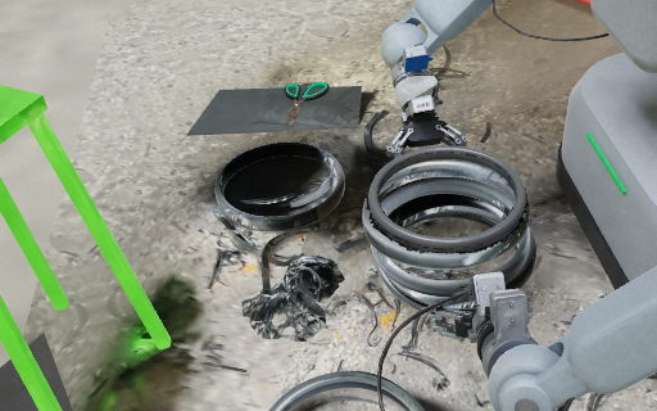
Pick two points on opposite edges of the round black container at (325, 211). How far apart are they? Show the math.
Real span ~ 25.8 cm
Opposite edges: (215, 193), (344, 180)
Span in pixels = sqrt((344 - 215)**2 + (193 - 180)**2) = 130 px
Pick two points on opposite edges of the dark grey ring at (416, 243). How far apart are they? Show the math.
Real span ~ 25.0 cm
Opposite edges: (366, 200), (525, 200)
Span in pixels = 525 - 366 = 159 px
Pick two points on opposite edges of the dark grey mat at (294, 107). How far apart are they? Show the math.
Real span ~ 37.0 cm
Opposite edges: (203, 112), (359, 105)
Span in pixels = sqrt((359 - 203)**2 + (112 - 105)**2) = 156 px
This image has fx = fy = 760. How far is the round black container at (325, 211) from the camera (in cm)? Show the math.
Distance from the camera = focal length * real span / span in pixels = 760 * 25.8 / 130 = 150.8 cm
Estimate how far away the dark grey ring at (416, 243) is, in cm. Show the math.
Distance from the camera = focal length * real span / span in pixels = 760 * 25.0 / 159 = 119.5 cm
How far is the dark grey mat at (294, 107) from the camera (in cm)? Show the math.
Distance from the camera = focal length * real span / span in pixels = 760 * 37.0 / 156 = 180.3 cm
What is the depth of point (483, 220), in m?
1.42
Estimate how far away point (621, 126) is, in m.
1.19
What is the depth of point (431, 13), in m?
1.43
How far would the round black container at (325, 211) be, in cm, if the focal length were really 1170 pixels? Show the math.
Distance from the camera = focal length * real span / span in pixels = 1170 * 25.8 / 130 = 232.2 cm
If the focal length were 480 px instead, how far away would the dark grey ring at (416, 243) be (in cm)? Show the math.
Distance from the camera = focal length * real span / span in pixels = 480 * 25.0 / 159 = 75.5 cm
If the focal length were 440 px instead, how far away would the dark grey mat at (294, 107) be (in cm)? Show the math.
Distance from the camera = focal length * real span / span in pixels = 440 * 37.0 / 156 = 104.4 cm
